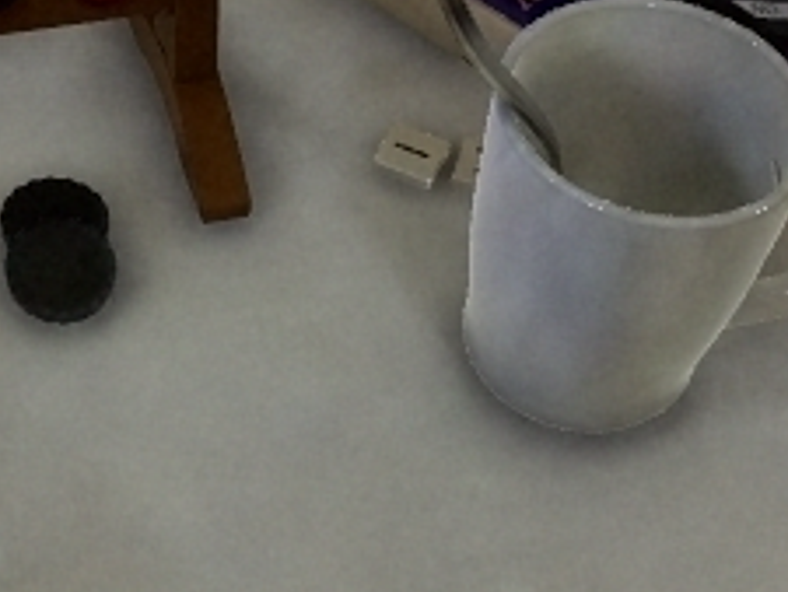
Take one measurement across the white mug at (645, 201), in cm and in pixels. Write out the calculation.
Real size ≈ 9.5 cm
Edge pixels: (532, 22), (726, 328)
Apparent size = √((726 - 532)² + (328 - 22)²) = 362 px
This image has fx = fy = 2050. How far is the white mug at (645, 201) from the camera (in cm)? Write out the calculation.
Distance = focal length × real size / apparent size = 2050 × 9.5 / 362 = 53.8 cm
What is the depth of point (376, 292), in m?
0.608
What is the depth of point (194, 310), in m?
0.599
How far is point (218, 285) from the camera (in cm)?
60.5
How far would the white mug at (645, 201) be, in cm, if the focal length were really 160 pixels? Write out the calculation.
Distance = focal length × real size / apparent size = 160 × 9.5 / 362 = 4.2 cm
